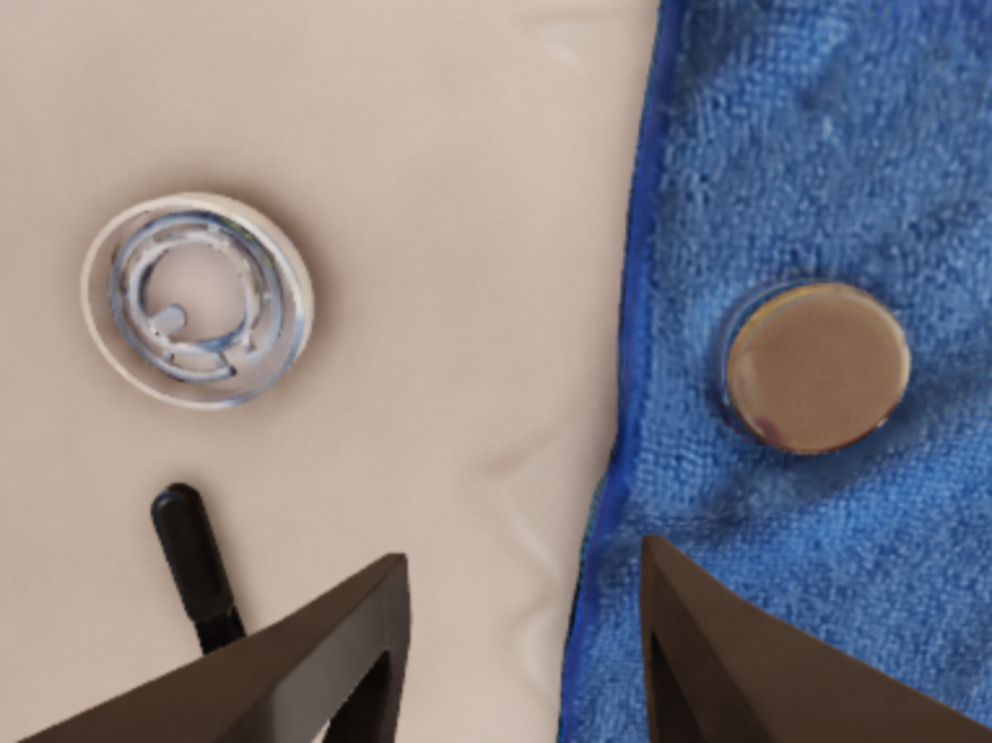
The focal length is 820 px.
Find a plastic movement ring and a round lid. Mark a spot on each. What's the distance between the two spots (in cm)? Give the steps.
Plastic movement ring: pixel (177, 315), depth ≈ 18.1 cm
Round lid: pixel (128, 359), depth ≈ 18.4 cm
Offset across the image ≈ 1.6 cm
Depth offset = 18.4 - 18.1 = 0.3 cm
Straight-line distance = √(offset across the image² + depth offset²) = √(1.6² + 0.3²) = 1.6 cm
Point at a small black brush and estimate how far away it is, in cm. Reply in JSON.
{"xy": [177, 523], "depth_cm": 20.0}
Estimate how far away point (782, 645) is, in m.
0.074
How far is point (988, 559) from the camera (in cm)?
20.5
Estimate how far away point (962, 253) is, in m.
0.179
